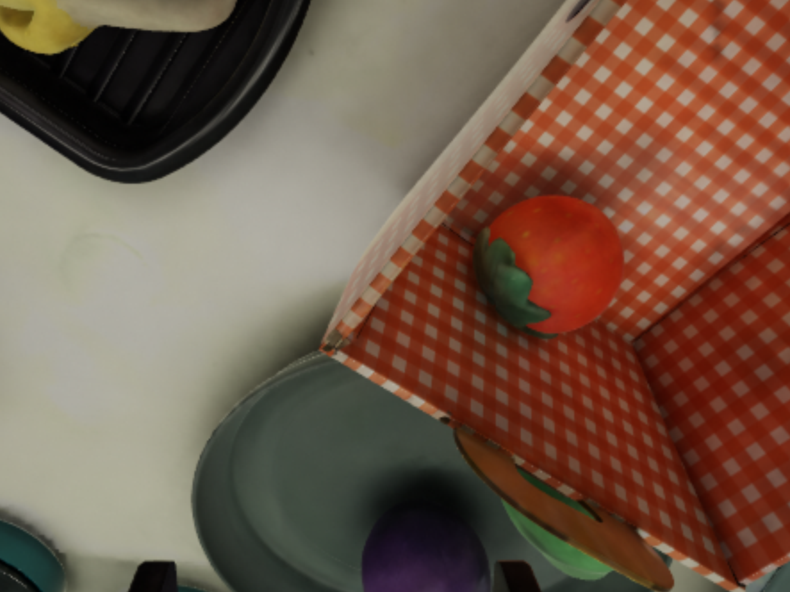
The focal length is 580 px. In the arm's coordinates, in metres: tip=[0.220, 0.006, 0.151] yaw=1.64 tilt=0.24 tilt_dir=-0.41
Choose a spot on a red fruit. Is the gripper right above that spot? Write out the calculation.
Red fruit: pixel (582, 254)
Spot straight below the gripper: (354, 370)
Error right in the picture ≈ 0.079 m
Error up in the picture ≈ 0.023 m
Picture right, in the arm's axes = (cos(yaw), sin(yaw)) = (cos(1.64), sin(1.64)) = (-0.069, 0.998)
Picture up, in the arm's axes = (-sin(yaw), cos(yaw)) = (-0.998, -0.069)
Move = error right * picture right + error up * picture up = 0.079 * (-0.069, 0.998) + 0.023 * (-0.998, -0.069) = (-0.028, 0.077) m
Goal = tip + move = (0.220, 0.006) + (-0.028, 0.077) = (0.192, 0.083) m
Length of the move = sqrt((-0.028)^2 + 0.077^2) = 0.082 m
Lined up (within 0.02 m)? 0.082 >= 0.02, so no
